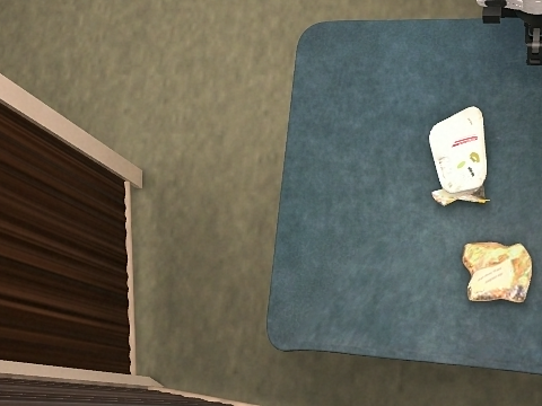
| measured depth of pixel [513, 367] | 5.0 ft. |
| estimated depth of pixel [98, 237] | 7.6 ft. |
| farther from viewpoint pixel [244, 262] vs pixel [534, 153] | Pixel [244, 262]. |
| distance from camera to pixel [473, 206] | 5.3 ft. |
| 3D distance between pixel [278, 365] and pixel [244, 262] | 1.1 ft. |
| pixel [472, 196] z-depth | 5.2 ft. |
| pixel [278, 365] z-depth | 7.8 ft. |
